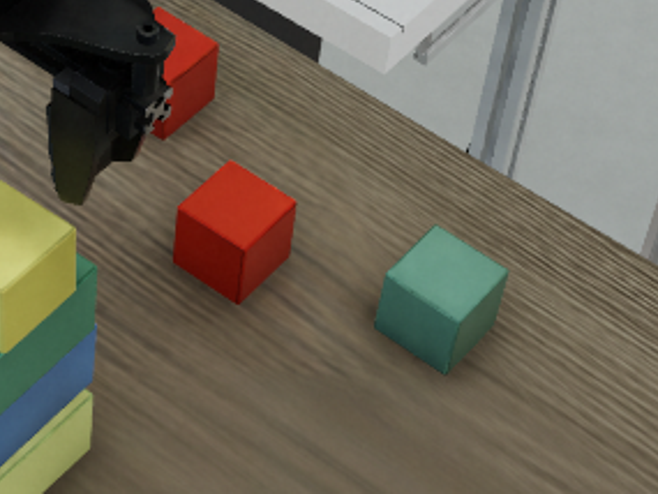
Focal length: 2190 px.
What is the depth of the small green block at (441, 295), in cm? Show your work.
True size ≈ 4.0 cm
Opposite edges: (406, 349), (474, 247)
Size in the image = sqrt((474 - 406)^2 + (349 - 247)^2) = 123 px
Depth = focal length * true size / size in the image = 2190 * 4.0 / 123 = 71.2 cm
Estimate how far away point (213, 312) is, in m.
0.731
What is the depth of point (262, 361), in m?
0.717
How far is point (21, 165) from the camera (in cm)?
77.3
